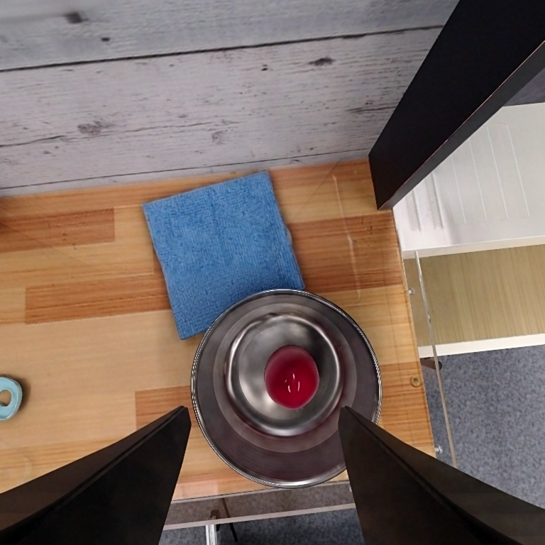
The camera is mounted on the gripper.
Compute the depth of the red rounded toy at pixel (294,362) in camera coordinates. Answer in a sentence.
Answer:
In camera coordinates, the red rounded toy at pixel (294,362) has a depth of 19 centimeters.
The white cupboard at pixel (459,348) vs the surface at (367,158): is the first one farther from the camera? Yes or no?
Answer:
yes
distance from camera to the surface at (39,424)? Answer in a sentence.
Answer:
In this image, the depth of the surface at (39,424) is roughly 23 centimeters.
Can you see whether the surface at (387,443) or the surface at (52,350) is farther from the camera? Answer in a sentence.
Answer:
Ranking the surface at (387,443) and the surface at (52,350) by depth, the farther comes out as the surface at (52,350).
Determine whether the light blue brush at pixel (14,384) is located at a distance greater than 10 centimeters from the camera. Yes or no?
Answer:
yes
